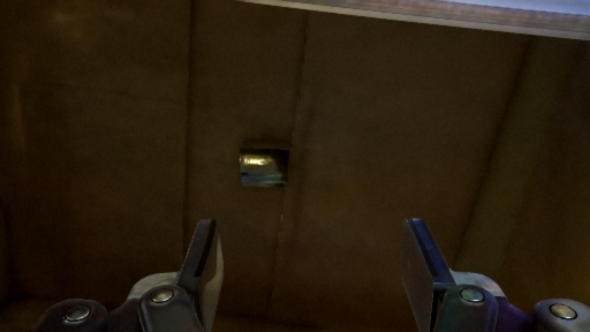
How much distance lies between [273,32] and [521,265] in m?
0.27

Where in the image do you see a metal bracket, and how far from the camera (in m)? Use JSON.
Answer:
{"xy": [257, 159], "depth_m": 0.433}

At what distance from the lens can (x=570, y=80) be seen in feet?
1.10

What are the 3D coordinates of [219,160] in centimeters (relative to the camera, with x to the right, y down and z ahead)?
(-7.0, -0.5, 45.5)

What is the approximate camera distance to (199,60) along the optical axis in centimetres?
41.8

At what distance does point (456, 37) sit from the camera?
40.6 centimetres

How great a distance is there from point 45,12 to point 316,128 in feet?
0.79

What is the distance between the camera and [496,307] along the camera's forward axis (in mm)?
115

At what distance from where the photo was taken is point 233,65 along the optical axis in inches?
16.50

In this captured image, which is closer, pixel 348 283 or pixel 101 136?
pixel 101 136

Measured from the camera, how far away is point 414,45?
0.41 meters

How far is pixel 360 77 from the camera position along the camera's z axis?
42.0 centimetres

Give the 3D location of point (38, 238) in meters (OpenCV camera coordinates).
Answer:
(-0.251, 0.070, 0.484)

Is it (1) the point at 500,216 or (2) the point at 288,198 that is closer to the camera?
(1) the point at 500,216

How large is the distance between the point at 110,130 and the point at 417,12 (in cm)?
34.7

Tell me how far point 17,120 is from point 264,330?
0.31 metres

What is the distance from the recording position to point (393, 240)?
0.49 m

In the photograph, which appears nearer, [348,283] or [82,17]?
[82,17]
